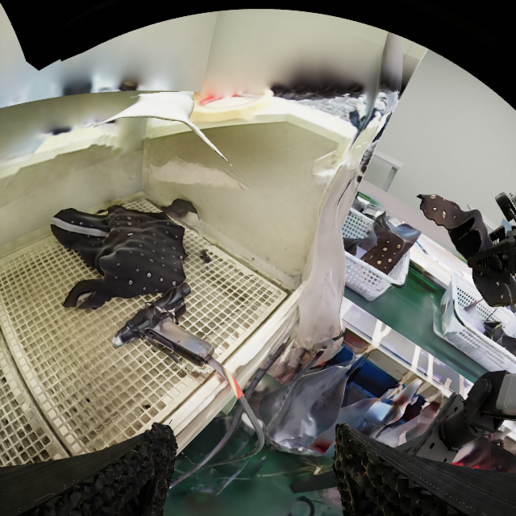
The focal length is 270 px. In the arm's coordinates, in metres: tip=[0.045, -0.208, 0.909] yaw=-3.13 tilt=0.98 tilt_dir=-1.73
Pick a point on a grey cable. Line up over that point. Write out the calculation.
Grey cable: pixel (260, 440)
Spot straight below the gripper: (187, 490)
Offset right in the picture ~ 0.070 m
Offset up in the picture ~ 0.061 m
Picture right, in the arm's axes = (cos(yaw), sin(yaw)) = (cos(-3.13), sin(-3.13)) = (-1.000, -0.012)
Picture up, in the arm's axes = (-sin(yaw), cos(yaw)) = (0.012, -1.000)
Move = offset right * picture right + offset up * picture up = 0.070 * (-1.000, -0.012) + 0.061 * (0.012, -1.000) = (-0.069, -0.062) m
Goal = tip + move = (0.045, -0.208) + (-0.069, -0.062) = (-0.024, -0.270) m
Distance to move = sqrt((-0.069)**2 + (-0.062)**2) = 0.093 m
Lined up to begin with (within 0.02 m)? 0.093 >= 0.02, so no
